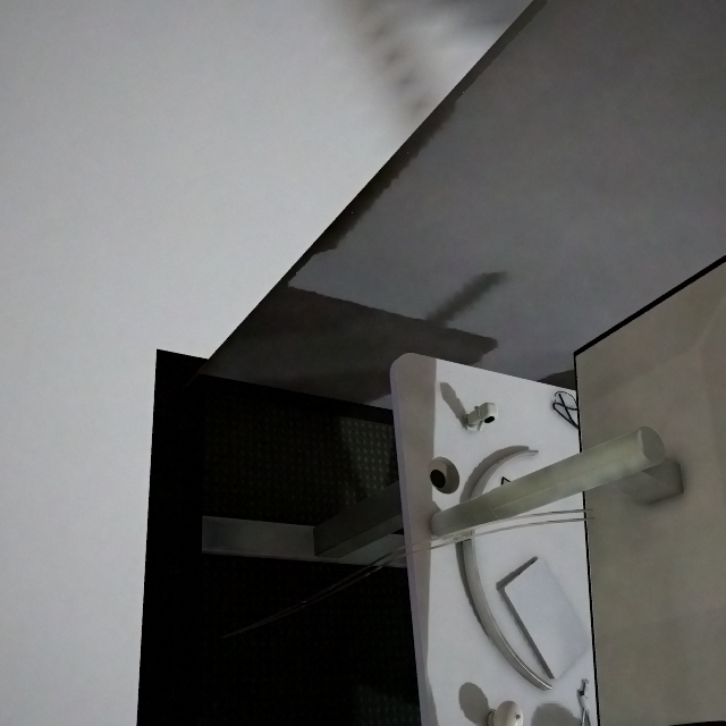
How far off is the small white gadget at [484, 413] from whoever took this picture? Use meters. Just the number.
=> 1.37
What's the range from the camera to the flat trackpad at [551, 639]? Use meters. Just the number.
=> 1.30
How far is pixel [497, 666] from where the picture was taken? Use meters. Just the number.
=> 1.24
Of pixel [667, 107] and pixel [234, 435], which one is farther from the camera?
=> pixel [234, 435]
Quick one: depth of pixel [457, 474]? Use meters. Just the number.
=> 1.36
How far does the camera sit from pixel [480, 543]? Use meters. Just the number.
=> 1.32
depth of pixel [489, 479]
Use meters. Just the number.
=> 1.37
